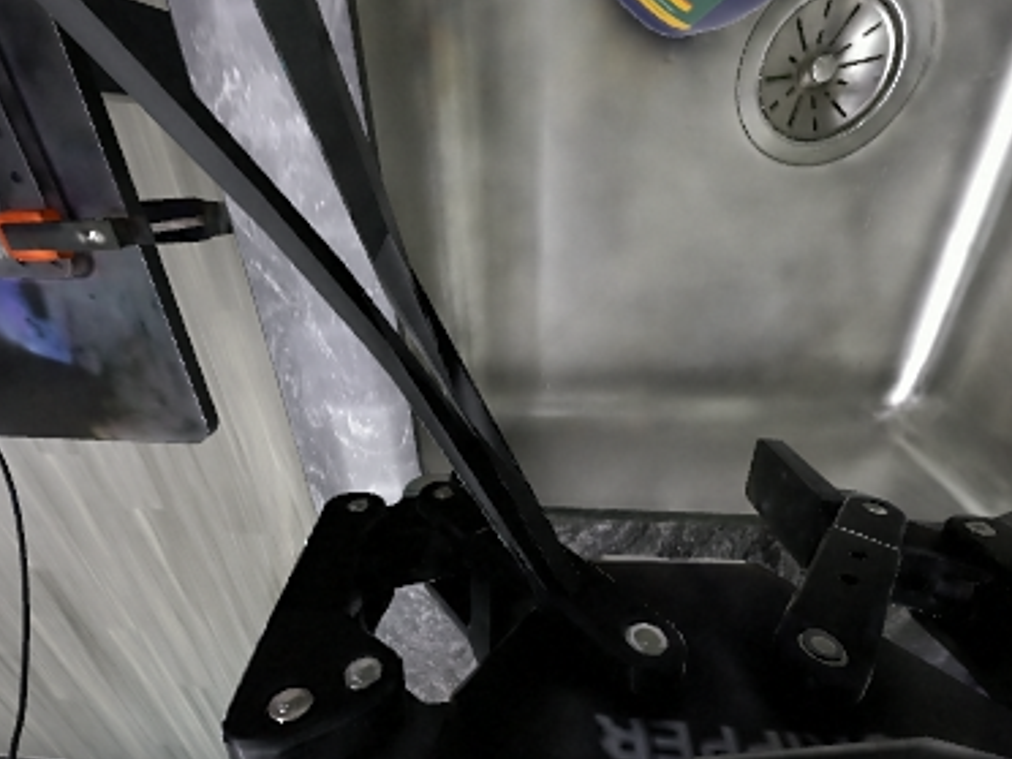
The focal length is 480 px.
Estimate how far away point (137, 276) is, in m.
0.338
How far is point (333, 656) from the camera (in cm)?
7.2
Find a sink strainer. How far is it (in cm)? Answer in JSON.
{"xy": [820, 58], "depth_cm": 32.3}
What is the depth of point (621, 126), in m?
0.348
